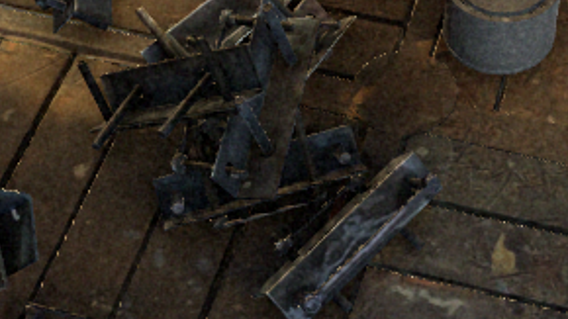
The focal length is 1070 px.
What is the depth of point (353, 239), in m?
0.733
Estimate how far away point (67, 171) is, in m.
0.799
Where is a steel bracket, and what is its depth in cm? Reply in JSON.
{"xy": [316, 261], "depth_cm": 72.1}
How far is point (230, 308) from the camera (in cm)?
73.9
